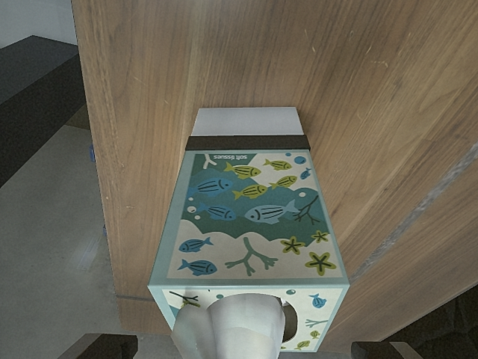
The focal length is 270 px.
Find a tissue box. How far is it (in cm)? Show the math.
Position in the image: (228, 244)
Opposite edges: (163, 226), (342, 259)
Size in pixels = sqrt((342 - 163)**2 + (259 - 226)**2) = 182 px
True size ~ 11.5 cm
Distance from the camera = focal length * true size / size in pixels = 270 * 11.5 / 182 = 17.1 cm
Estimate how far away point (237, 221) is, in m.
0.189
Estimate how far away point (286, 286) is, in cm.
14.5
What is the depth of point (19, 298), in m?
0.762
